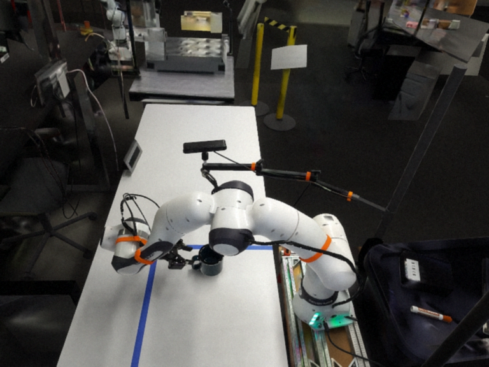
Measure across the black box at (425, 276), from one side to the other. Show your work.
True size: about 12.5 cm
Opposite edges: (422, 291), (430, 256)
Apparent size = sqrt((430 - 422)^2 + (291 - 256)^2) = 36 px
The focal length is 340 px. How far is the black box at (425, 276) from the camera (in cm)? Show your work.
Depth = focal length * true size / apparent size = 340 * 12.5 / 36 = 118.1 cm
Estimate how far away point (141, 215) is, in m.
1.62
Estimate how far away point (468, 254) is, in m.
1.26
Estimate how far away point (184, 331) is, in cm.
122.6
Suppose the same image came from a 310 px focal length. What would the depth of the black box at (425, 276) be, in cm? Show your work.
Depth = focal length * true size / apparent size = 310 * 12.5 / 36 = 107.6 cm
